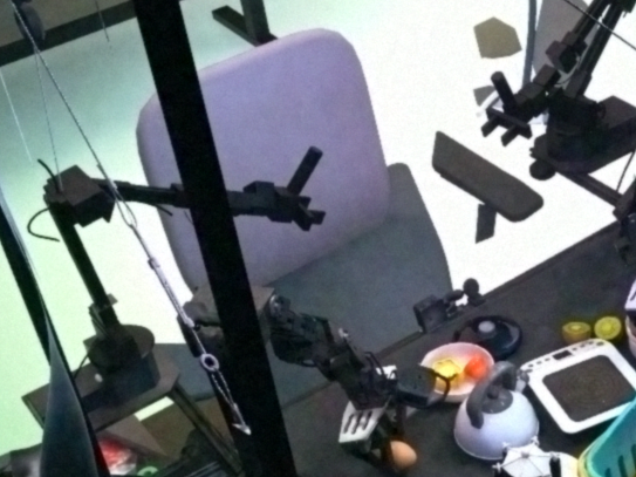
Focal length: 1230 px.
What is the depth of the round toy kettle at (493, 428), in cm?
183.9
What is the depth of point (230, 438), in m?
1.869
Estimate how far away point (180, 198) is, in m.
1.839
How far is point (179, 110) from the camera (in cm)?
71.1
